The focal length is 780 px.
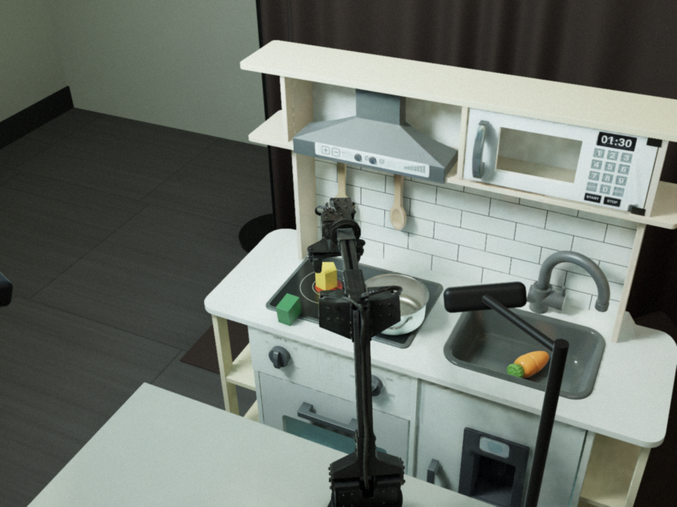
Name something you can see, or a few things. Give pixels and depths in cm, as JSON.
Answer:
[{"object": "faucet", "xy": [561, 255], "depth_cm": 128.8}, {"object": "green block", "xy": [286, 308], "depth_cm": 133.9}, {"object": "microwave", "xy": [539, 165], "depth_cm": 117.8}, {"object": "wooden spoon", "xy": [396, 215], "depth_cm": 142.8}]

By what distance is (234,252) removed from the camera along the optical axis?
8.272ft

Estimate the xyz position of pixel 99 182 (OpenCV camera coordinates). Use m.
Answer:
(-0.894, -0.266, 2.915)

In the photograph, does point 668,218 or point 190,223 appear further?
point 190,223

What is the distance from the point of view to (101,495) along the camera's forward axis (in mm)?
1212

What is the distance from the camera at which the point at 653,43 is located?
1.831 m

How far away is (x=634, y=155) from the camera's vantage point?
1096mm

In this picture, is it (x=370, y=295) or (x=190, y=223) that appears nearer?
(x=370, y=295)

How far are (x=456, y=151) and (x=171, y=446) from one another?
675mm

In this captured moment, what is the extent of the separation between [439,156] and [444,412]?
421mm

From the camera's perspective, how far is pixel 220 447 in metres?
1.286

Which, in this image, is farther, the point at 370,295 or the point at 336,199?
the point at 336,199

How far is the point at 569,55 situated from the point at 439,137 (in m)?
0.776

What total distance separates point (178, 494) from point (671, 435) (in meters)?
1.219

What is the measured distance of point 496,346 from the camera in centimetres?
139.5

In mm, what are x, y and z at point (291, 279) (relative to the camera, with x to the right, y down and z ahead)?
(-89, 48, 1463)

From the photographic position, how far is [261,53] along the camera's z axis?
1.332 meters

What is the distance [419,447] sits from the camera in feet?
4.478
